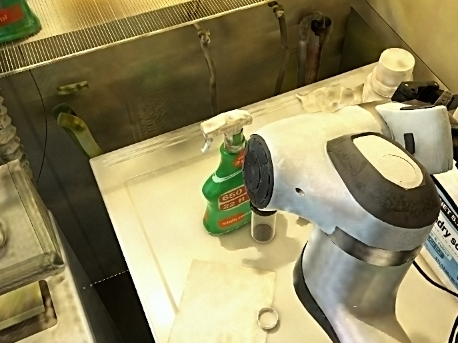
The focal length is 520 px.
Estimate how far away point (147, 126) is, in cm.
145.1
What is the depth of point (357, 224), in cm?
42.3
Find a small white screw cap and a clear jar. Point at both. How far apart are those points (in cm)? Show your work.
Small white screw cap: at (271, 317), depth ~ 83.7 cm
Clear jar: at (266, 223), depth ~ 86.4 cm
Gap in the image plane ~ 15.0 cm
Depth gap = 86.4 - 83.7 = 2.7 cm
Distance = sqrt(gap in the image plane**2 + depth gap**2) = sqrt(15.0**2 + 2.7**2) = 15.2 cm
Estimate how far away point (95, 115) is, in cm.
134.1
